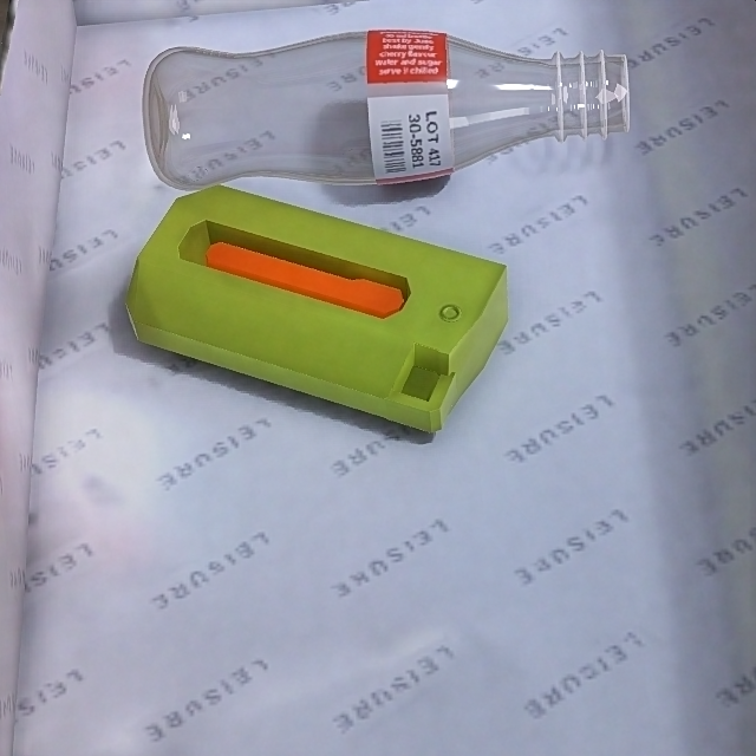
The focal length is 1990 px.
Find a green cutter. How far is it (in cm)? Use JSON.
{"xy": [388, 320], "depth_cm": 38.6}
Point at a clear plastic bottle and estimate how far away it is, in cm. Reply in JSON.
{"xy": [230, 129], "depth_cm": 41.6}
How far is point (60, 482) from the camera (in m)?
0.389
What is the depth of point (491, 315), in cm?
39.2
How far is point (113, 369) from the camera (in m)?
0.406
